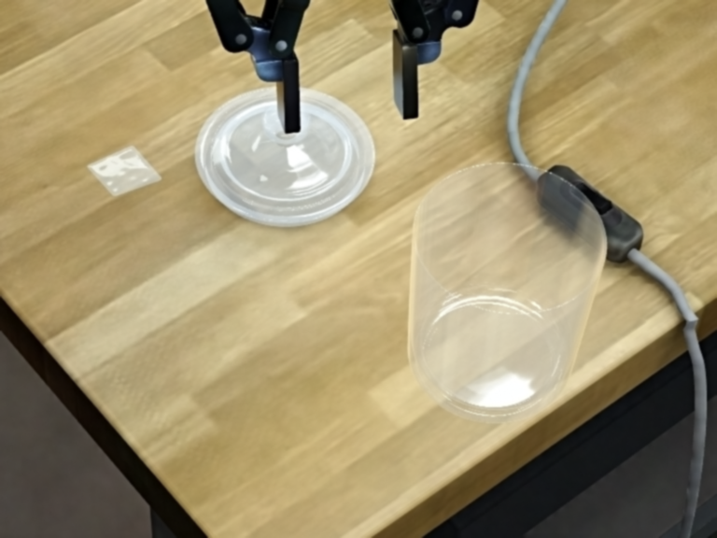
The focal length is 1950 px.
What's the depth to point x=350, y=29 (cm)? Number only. 108.3
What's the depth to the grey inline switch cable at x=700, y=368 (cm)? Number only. 97.5
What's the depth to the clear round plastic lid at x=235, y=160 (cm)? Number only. 99.8
